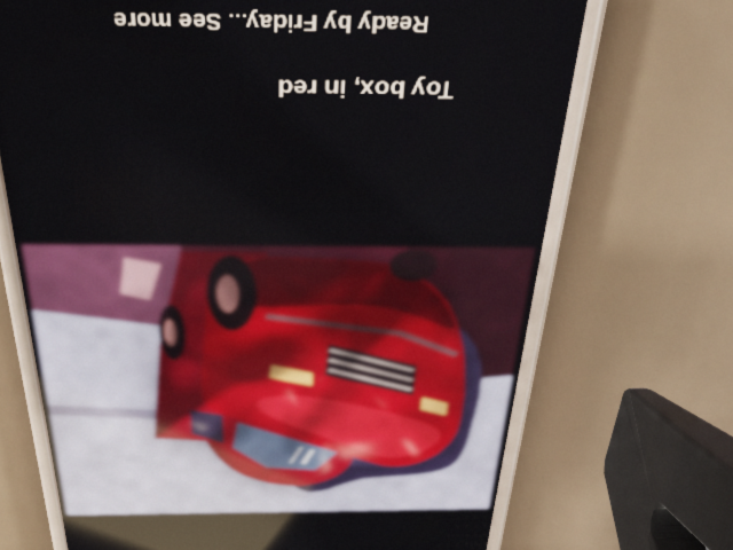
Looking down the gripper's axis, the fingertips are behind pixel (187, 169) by 0.9 in.
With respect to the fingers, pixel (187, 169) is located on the left.
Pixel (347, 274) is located 1.1 in from the end effector's fingertips.
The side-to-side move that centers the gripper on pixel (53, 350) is 1.3 in left.
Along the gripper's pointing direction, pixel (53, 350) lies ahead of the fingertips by 0.9 in.
